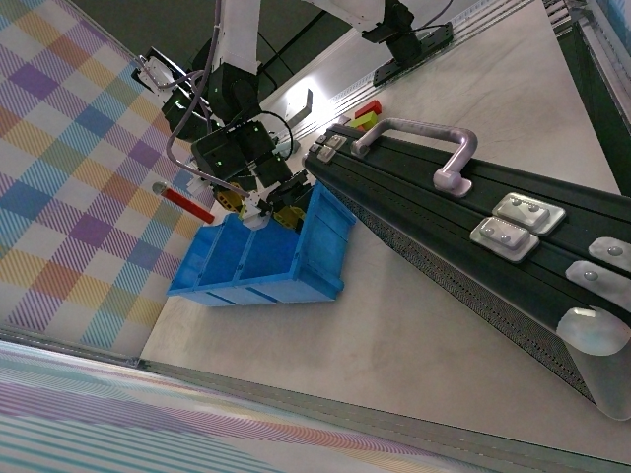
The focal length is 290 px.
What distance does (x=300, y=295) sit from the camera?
0.490 m

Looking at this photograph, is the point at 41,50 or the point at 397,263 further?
the point at 41,50

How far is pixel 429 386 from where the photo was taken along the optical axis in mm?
321

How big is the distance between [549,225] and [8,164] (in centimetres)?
121.1

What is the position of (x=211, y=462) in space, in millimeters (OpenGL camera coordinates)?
(-36, -78, -100)

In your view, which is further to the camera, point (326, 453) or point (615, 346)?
point (326, 453)

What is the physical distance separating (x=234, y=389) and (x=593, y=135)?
719mm

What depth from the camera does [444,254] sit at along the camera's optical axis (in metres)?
0.157

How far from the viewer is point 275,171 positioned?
0.486 metres

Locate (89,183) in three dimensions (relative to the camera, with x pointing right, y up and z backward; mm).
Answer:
(-746, 174, -950)

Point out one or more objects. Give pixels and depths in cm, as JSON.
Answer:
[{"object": "red toy microphone", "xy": [173, 195], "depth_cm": 99.0}, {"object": "black case", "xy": [494, 243], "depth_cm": 13.5}, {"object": "blue bin", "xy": [193, 270], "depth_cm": 75.0}]

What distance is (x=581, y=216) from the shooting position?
121 mm

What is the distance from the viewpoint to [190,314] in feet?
2.650

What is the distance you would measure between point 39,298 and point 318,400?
0.859 meters

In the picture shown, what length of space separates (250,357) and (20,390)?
1.412ft

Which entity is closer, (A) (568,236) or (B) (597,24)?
(A) (568,236)

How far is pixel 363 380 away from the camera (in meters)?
0.375

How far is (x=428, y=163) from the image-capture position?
0.643 ft
